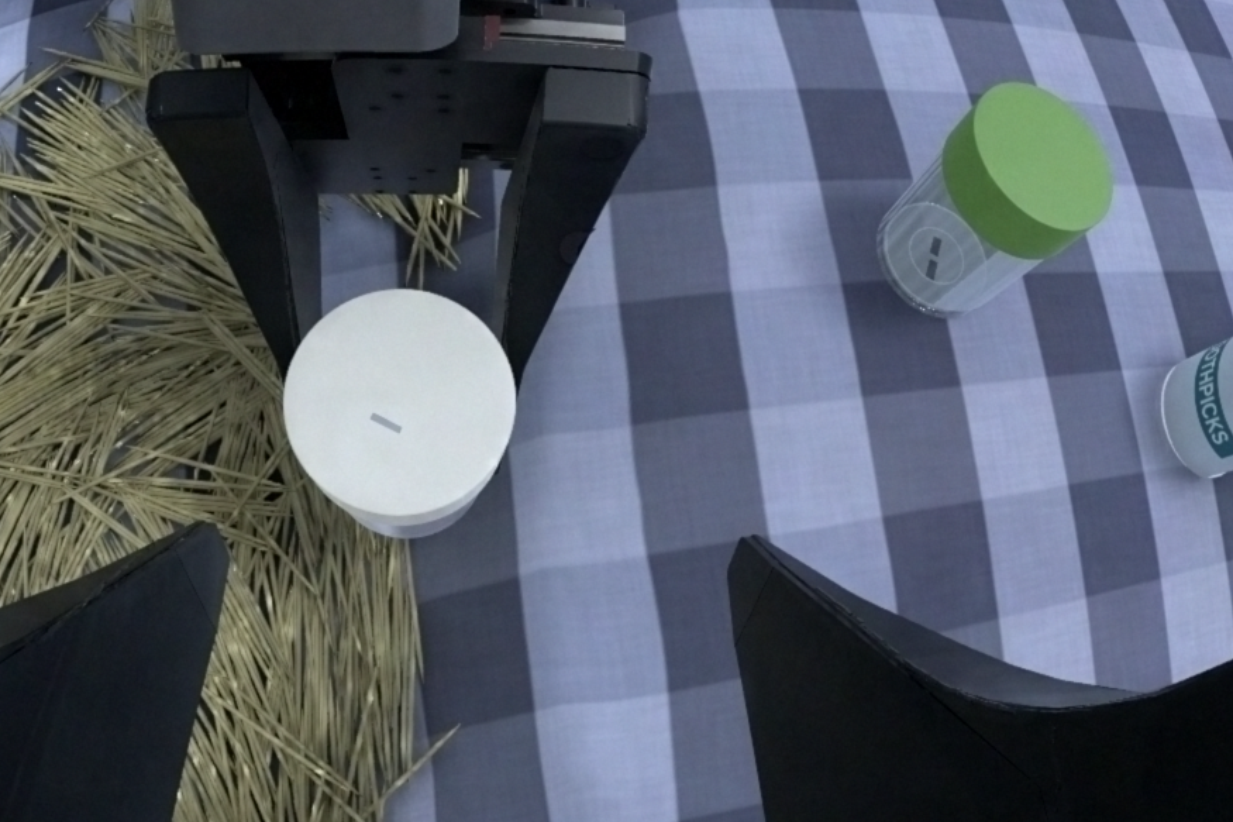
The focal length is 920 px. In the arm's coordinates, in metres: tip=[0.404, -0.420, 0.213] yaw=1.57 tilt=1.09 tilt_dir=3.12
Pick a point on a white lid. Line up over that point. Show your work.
White lid: at (410, 392)
Where the gripper would land: (472, 589)
Error right in the image ≈ -0.014 m
Error up in the image ≈ 0.034 m
Image right, in the arm's axes = (cos(yaw), sin(yaw)) = (cos(1.57), sin(1.57)) = (0.001, 1.000)
Image up, in the arm's axes = (-sin(yaw), cos(yaw)) = (-1.000, 0.001)
Move = error right × image right + error up × image up = -0.014 × (0.001, 1.000) + 0.034 × (-1.000, 0.001) = (-0.034, -0.014) m
Target = tip + move = (0.404, -0.420) + (-0.034, -0.014) = (0.370, -0.434) m
Length of the move = √((-0.034)² + (-0.014)²) = 0.037 m
Already lined up (within 0.02 m)? 0.037 ≥ 0.02, so no
